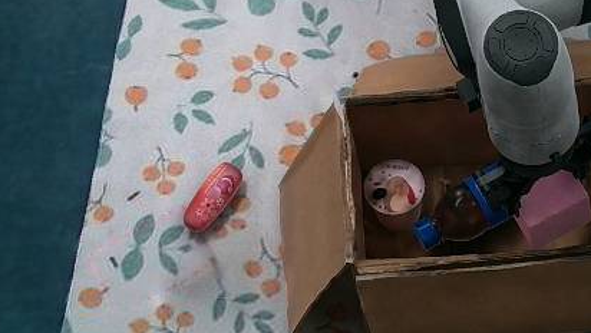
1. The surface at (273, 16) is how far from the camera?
Around 11.8 ft
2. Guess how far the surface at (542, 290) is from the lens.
Around 10.9 ft
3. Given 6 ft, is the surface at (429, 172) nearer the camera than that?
No
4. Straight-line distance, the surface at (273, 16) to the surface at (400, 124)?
Around 0.9 ft
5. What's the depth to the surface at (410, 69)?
Around 11.4 ft
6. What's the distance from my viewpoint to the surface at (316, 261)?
Around 11.0 ft
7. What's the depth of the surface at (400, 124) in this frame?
Around 11.2 ft
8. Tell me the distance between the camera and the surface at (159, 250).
Around 11.5 ft
